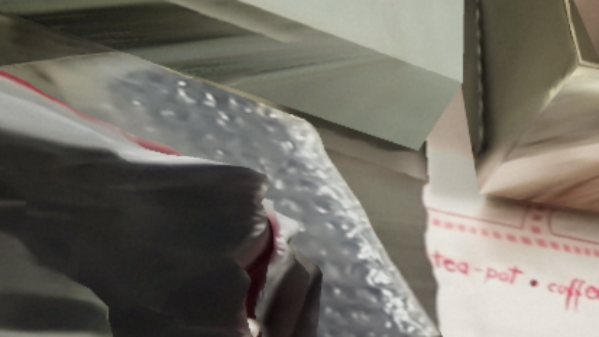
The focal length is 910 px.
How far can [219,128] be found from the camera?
1.291 feet

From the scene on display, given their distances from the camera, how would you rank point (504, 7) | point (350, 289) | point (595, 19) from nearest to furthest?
1. point (350, 289)
2. point (504, 7)
3. point (595, 19)

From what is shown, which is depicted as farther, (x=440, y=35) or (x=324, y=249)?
(x=440, y=35)

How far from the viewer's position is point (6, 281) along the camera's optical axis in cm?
28.2

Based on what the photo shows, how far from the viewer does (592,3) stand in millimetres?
537

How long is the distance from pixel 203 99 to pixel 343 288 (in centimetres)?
10.4

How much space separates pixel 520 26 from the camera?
424 mm

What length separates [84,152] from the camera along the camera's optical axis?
0.322 meters

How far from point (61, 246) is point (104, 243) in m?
0.016

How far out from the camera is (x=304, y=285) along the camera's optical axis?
0.338 meters

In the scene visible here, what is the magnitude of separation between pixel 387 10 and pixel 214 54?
0.080 metres

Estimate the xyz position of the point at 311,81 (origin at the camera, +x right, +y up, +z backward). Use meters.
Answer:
(0.006, 0.039, -0.415)

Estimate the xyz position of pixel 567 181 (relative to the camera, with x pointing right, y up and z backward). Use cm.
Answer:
(13.0, -0.6, -43.0)

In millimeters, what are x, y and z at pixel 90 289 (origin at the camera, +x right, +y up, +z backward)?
(-63, -37, -282)

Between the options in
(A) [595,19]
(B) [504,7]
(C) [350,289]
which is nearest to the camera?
(C) [350,289]

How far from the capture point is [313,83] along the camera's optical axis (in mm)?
415

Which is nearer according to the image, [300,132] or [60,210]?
[60,210]

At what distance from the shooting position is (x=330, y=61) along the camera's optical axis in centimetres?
40.4

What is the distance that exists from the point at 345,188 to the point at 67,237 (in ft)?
0.446

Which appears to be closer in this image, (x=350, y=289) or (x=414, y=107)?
(x=350, y=289)

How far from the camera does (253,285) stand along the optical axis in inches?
12.85

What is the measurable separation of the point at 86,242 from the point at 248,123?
0.385ft

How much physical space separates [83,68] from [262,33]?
7.5 cm
